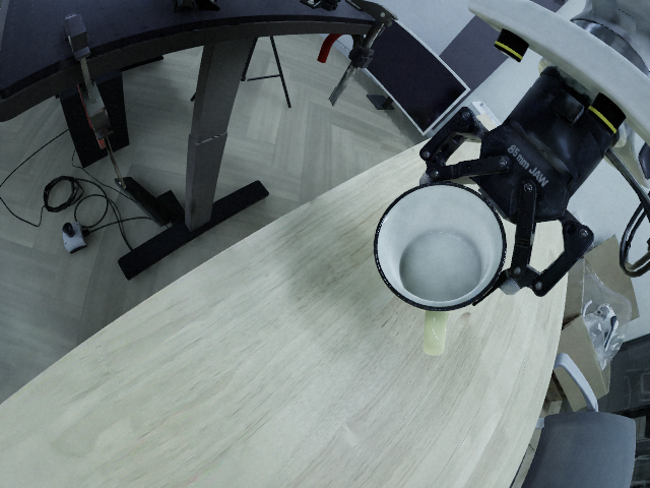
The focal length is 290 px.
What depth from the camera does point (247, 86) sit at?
52.20 inches

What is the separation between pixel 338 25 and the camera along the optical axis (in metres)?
0.385

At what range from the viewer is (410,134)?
1783mm

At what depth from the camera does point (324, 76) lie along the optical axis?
1.658 m

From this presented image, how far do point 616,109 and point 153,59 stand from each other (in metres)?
1.712

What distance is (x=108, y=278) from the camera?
73.1 centimetres

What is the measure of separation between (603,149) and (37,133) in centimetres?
162.5

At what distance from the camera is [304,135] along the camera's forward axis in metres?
1.338

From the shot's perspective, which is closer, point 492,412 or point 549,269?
point 549,269

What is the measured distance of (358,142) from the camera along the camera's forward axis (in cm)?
149.1

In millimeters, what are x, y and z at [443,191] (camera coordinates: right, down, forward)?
(90, -40, 203)

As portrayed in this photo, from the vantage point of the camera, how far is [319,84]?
5.218 feet

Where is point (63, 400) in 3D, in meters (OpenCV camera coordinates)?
(-0.202, 0.121, 0.131)

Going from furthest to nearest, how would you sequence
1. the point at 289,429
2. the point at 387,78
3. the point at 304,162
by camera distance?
the point at 387,78
the point at 304,162
the point at 289,429

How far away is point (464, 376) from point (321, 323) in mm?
204

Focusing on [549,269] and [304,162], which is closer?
[549,269]

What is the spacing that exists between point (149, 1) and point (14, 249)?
99.9 cm
